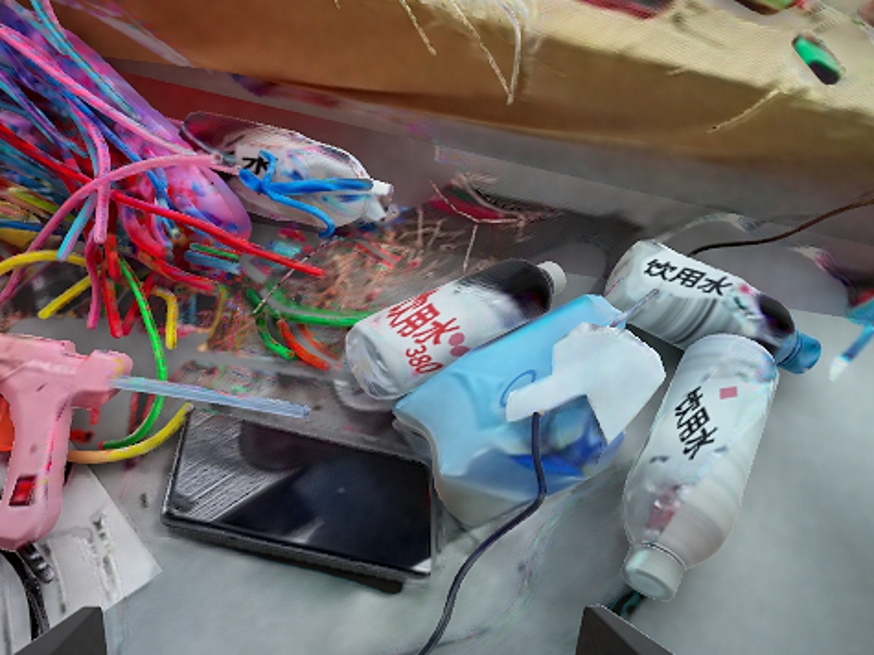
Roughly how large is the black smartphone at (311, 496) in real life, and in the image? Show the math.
Actual size: about 15.6 cm
Endpoints: (173, 464), (432, 524)
Size in pixels = sqrt((432 - 173)^2 + (524 - 464)^2) = 266 px
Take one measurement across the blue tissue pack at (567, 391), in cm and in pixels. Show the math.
Actual size: about 13.9 cm
Endpoints: (432, 469), (649, 346)
Size in pixels = sqrt((649 - 432)^2 + (469 - 346)^2) = 249 px
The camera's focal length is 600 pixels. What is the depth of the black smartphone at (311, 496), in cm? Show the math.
Depth = focal length * actual size / size in pixels = 600 * 15.6 / 266 = 35.2 cm
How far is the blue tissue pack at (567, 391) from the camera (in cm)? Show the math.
Depth = focal length * actual size / size in pixels = 600 * 13.9 / 249 = 33.5 cm
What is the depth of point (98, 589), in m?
0.316
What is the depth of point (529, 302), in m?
0.413
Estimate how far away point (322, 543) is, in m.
0.343
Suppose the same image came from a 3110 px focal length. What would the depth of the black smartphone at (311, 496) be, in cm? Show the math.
Depth = focal length * actual size / size in pixels = 3110 * 15.6 / 266 = 182.4 cm
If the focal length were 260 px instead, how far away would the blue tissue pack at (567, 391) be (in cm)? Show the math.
Depth = focal length * actual size / size in pixels = 260 * 13.9 / 249 = 14.5 cm
